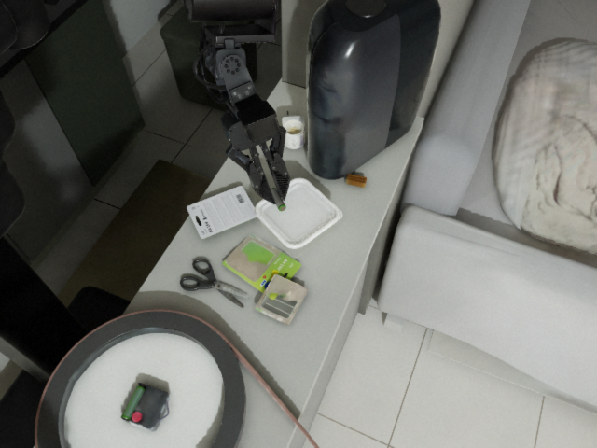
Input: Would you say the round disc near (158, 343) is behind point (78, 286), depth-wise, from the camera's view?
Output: no
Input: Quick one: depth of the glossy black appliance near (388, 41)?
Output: 86.1 centimeters
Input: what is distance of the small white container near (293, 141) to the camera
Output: 108.2 centimeters
